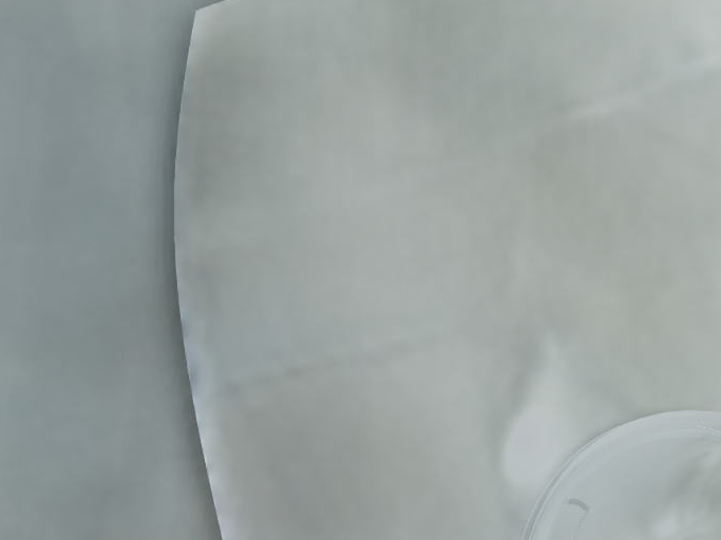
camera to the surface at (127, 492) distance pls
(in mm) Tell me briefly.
About 188 mm.
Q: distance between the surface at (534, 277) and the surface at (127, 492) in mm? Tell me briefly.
85 mm or so.
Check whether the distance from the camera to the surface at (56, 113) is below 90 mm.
nope
